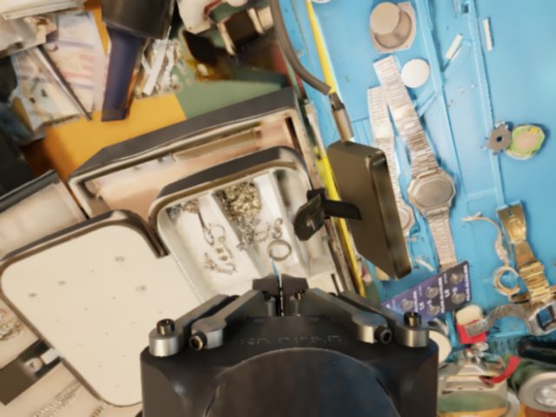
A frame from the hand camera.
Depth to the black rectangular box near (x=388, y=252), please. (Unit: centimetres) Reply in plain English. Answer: Seen from the camera, the black rectangular box near (x=388, y=252) lies at a depth of 18.6 centimetres.
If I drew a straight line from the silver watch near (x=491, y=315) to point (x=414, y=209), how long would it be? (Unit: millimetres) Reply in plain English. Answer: The vector from the silver watch near (x=491, y=315) to point (x=414, y=209) has a length of 141 millimetres.
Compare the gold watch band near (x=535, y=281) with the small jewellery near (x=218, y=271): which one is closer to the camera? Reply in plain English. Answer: Between the gold watch band near (x=535, y=281) and the small jewellery near (x=218, y=271), the one more in the foreground is the small jewellery.
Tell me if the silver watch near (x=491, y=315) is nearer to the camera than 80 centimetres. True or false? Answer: True.
